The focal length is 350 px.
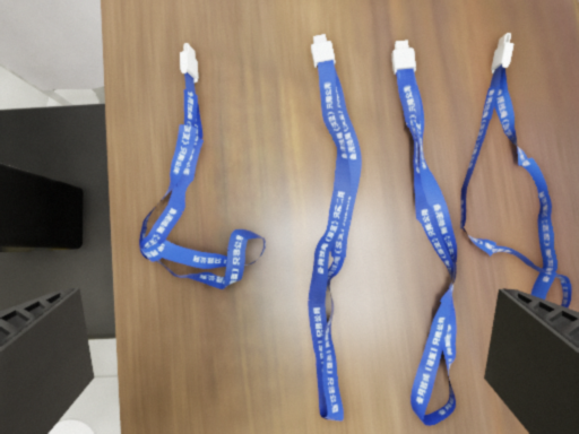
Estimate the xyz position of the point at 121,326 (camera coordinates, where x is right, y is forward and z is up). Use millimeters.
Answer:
(-194, 408, -126)

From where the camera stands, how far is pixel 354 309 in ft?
1.33

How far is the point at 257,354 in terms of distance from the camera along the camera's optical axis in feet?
1.31

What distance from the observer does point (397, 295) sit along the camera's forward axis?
40.5 centimetres

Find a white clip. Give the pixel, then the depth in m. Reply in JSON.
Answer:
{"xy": [325, 50], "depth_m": 0.428}

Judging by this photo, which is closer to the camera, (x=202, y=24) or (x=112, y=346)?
(x=202, y=24)

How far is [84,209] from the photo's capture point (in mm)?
849

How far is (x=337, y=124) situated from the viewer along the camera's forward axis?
0.42m

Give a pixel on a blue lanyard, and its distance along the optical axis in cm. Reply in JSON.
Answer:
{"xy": [157, 236], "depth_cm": 41.2}

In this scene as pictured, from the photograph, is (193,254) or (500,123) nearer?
(193,254)

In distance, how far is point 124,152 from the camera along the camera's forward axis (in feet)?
1.41

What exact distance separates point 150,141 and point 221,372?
0.28m

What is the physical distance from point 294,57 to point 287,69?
18 millimetres

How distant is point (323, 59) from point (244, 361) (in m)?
0.37

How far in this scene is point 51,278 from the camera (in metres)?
0.83

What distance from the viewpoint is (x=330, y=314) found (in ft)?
1.26

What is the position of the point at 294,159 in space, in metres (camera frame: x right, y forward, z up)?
(0.006, 0.425, 0.069)

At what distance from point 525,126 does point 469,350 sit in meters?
0.27
